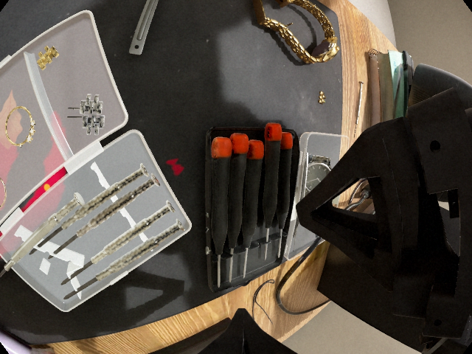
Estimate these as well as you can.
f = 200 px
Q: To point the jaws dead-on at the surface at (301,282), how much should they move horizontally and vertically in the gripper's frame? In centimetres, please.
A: right by 8.9 cm, then down by 7.0 cm
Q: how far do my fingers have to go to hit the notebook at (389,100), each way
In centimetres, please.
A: right by 21.4 cm, then up by 18.7 cm, then forward by 11.4 cm
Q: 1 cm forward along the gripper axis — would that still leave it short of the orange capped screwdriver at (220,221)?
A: yes
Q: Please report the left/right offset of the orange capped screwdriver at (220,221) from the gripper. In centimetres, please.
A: left by 1.3 cm
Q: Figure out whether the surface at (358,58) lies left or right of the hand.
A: right
